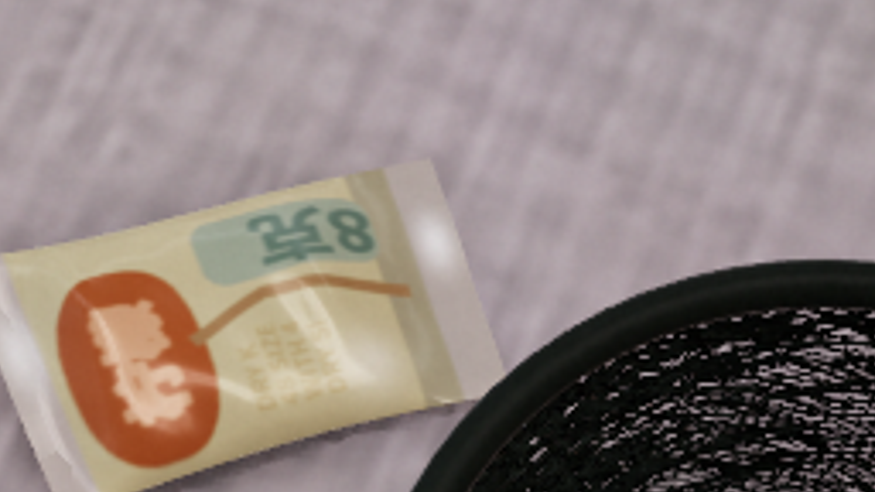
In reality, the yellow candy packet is 1.3 inches wide.
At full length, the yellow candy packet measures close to 2.5 inches.
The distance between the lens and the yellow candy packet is 12.8 inches.
